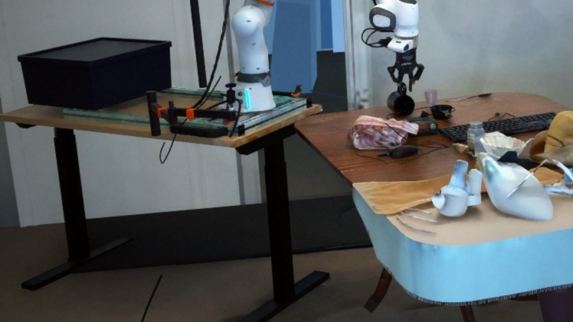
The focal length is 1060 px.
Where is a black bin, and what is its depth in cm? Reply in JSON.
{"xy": [78, 67], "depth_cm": 409.7}
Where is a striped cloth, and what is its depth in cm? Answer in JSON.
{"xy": [376, 131], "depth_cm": 351.3}
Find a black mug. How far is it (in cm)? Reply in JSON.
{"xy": [407, 104], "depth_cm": 399.8}
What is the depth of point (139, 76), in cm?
431.9
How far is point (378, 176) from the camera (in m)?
3.233
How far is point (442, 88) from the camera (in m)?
5.467
